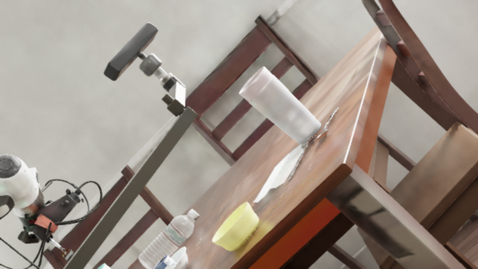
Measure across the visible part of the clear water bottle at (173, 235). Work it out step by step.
Physical size ~ 17.9 cm
Edge pixels: (144, 266), (191, 217)
Size in the image = sqrt((191 - 144)**2 + (266 - 217)**2) = 68 px
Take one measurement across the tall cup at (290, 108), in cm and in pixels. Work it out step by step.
Physical size ~ 7.9 cm
Edge pixels: (276, 124), (298, 100)
Size in the image = sqrt((298 - 276)**2 + (124 - 100)**2) = 33 px
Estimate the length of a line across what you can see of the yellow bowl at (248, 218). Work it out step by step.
Physical size ~ 10.5 cm
Edge pixels: (220, 245), (253, 212)
Size in the image = sqrt((253 - 220)**2 + (245 - 212)**2) = 47 px
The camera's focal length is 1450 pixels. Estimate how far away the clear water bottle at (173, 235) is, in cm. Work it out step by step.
Depth = focal length * physical size / size in the image = 1450 * 17.9 / 68 = 381.7 cm
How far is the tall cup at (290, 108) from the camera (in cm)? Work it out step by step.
Depth = focal length * physical size / size in the image = 1450 * 7.9 / 33 = 347.1 cm
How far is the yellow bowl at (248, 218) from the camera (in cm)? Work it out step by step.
Depth = focal length * physical size / size in the image = 1450 * 10.5 / 47 = 323.9 cm
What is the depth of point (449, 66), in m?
4.541
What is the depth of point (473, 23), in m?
4.476
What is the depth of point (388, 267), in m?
3.430
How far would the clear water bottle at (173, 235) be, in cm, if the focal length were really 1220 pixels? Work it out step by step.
Depth = focal length * physical size / size in the image = 1220 * 17.9 / 68 = 321.1 cm
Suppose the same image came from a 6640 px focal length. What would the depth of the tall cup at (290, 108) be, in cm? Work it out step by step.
Depth = focal length * physical size / size in the image = 6640 * 7.9 / 33 = 1589.6 cm
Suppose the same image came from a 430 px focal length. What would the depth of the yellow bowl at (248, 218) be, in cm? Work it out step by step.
Depth = focal length * physical size / size in the image = 430 * 10.5 / 47 = 96.1 cm
